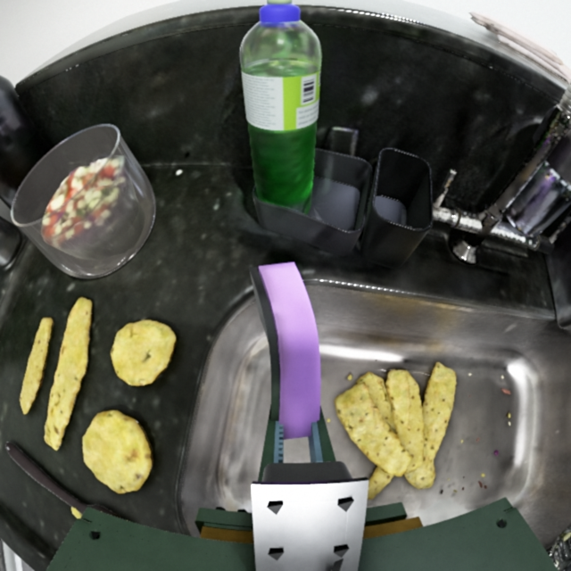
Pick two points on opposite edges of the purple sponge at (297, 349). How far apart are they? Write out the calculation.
Actual span ~ 2.7 cm
Opposite edges: (269, 353), (319, 346)
Apparent span = sqrt((319 - 269)**2 + (353 - 346)**2) = 50 px
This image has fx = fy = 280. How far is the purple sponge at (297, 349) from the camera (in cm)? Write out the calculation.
Distance from the camera = focal length * actual span / apparent span = 280 * 2.7 / 50 = 15.1 cm
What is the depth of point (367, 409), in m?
0.35
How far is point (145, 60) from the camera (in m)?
0.20
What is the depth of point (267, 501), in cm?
5.1
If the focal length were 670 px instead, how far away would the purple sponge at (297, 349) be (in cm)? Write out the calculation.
Distance from the camera = focal length * actual span / apparent span = 670 * 2.7 / 50 = 36.2 cm
